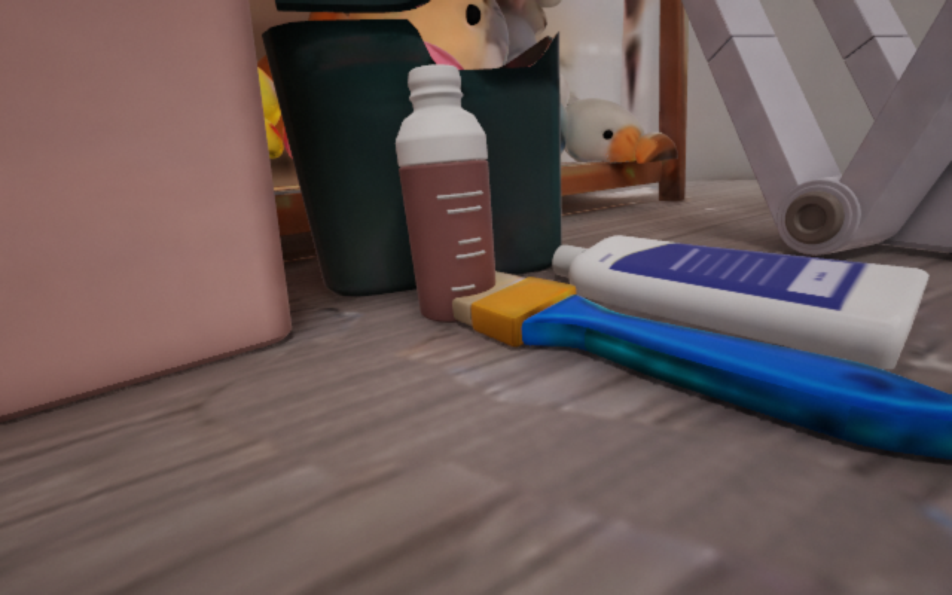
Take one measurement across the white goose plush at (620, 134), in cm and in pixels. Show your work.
Real size ≈ 6.4 cm
Opposite edges: (620, 161), (622, 107)
Size in the image = √((622 - 620)² + (161 - 107)²) = 54 px
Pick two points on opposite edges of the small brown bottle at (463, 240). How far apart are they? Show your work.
Real size ≈ 3.7 cm
Opposite edges: (410, 246), (493, 238)
Size in the image = √((493 - 410)² + (246 - 238)²) = 83 px
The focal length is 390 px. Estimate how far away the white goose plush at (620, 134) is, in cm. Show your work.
Distance from the camera = focal length · real size / size in the image = 390 · 6.4 / 54 = 46.2 cm
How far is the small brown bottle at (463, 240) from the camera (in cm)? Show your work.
Distance from the camera = focal length · real size / size in the image = 390 · 3.7 / 83 = 17.4 cm
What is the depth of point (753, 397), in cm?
9.8
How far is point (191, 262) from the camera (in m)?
0.14
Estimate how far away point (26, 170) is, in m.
0.11
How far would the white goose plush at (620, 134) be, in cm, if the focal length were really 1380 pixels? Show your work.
Distance from the camera = focal length · real size / size in the image = 1380 · 6.4 / 54 = 163.6 cm
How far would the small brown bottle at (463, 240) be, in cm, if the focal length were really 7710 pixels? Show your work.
Distance from the camera = focal length · real size / size in the image = 7710 · 3.7 / 83 = 343.7 cm
